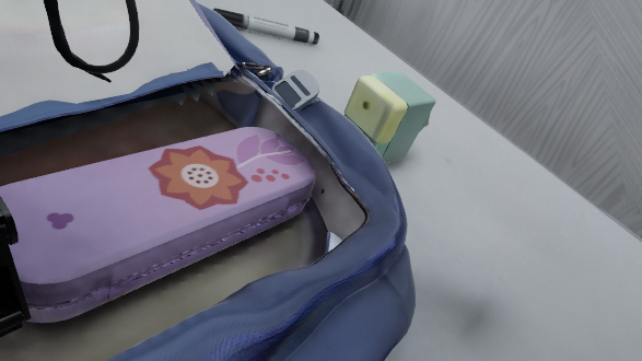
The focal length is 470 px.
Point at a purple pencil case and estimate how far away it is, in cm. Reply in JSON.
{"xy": [167, 224], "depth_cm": 27.5}
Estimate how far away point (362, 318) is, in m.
0.222
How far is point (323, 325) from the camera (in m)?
0.209
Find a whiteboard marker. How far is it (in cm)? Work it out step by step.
Pixel: (271, 31)
Edges: (249, 23), (319, 39)
Size in pixels = √((319 − 249)² + (39 − 23)²) = 72 px
Actual size ≈ 9.7 cm
Depth = focal length × actual size / size in pixels = 470 × 9.7 / 72 = 63.3 cm
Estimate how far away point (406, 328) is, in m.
0.247
